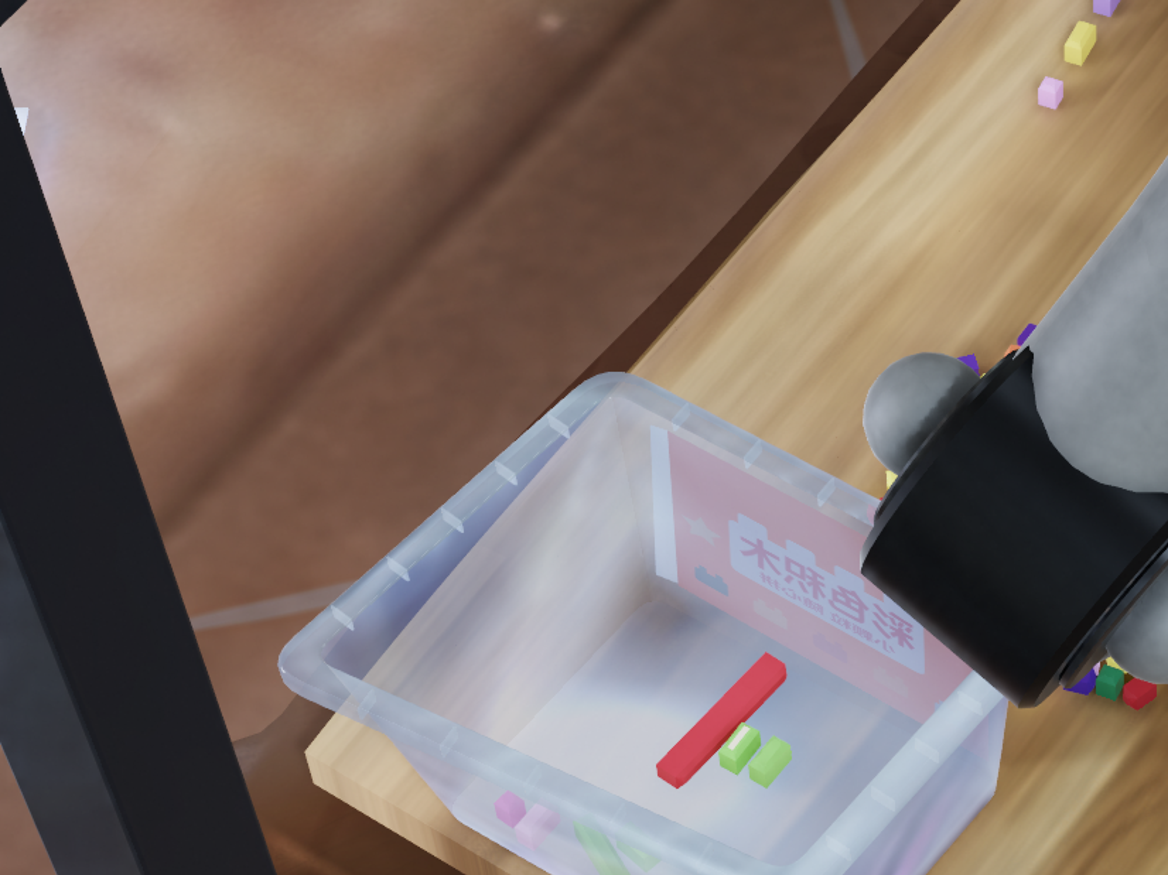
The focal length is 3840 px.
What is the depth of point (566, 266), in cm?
222.4
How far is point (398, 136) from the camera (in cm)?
229.8
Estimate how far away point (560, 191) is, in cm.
226.1
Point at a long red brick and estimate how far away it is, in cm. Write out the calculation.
Location: (676, 764)
Edges: (664, 780), (780, 660)
Size in pixels = sqrt((780 - 664)^2 + (780 - 660)^2) = 167 px
Physical size: about 6.7 cm
Distance = focal length * physical size / size in pixels = 3840 * 6.7 / 167 = 154.1 cm
